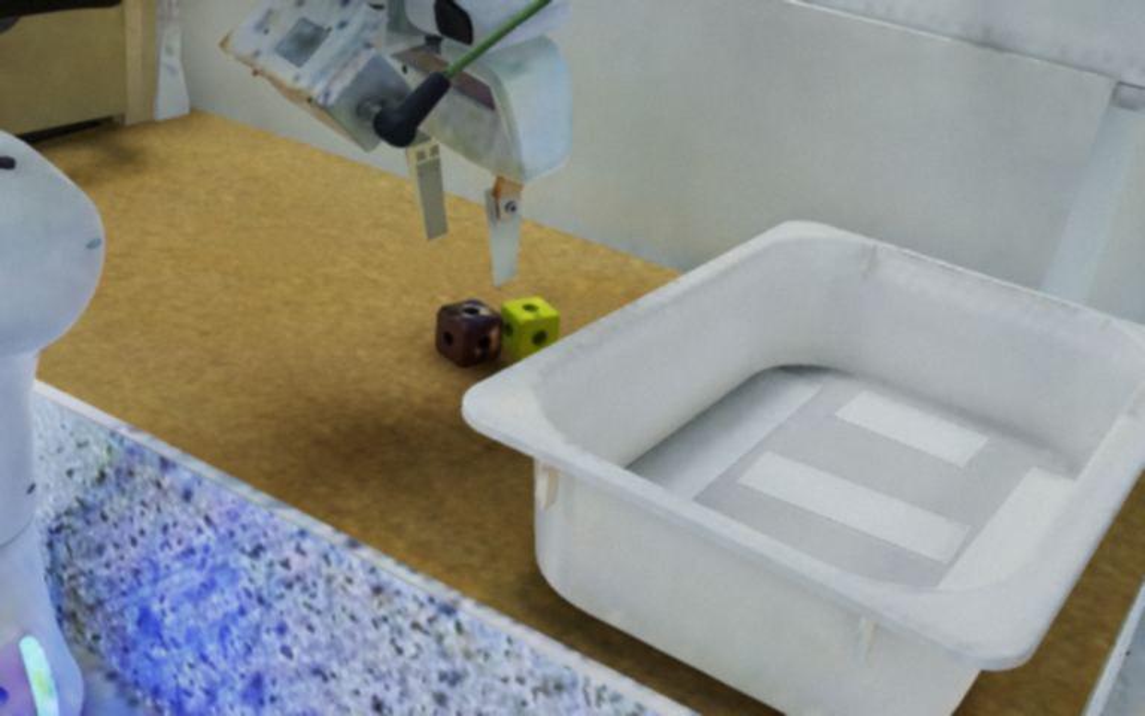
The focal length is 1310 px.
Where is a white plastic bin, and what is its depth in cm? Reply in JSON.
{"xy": [935, 472], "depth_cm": 84.8}
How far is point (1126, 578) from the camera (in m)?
0.767
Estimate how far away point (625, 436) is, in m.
0.800
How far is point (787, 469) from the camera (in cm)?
83.1
